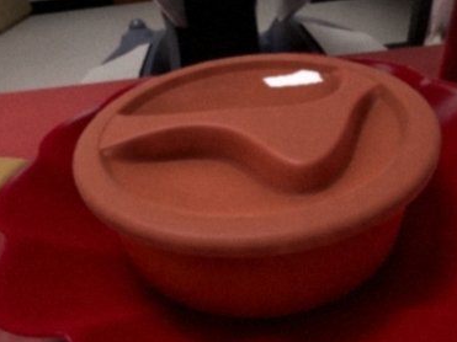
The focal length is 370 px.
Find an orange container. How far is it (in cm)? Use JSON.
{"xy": [205, 174], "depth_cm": 13.0}
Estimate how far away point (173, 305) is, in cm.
12.1
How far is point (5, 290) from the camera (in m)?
0.104
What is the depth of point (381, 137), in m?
0.126
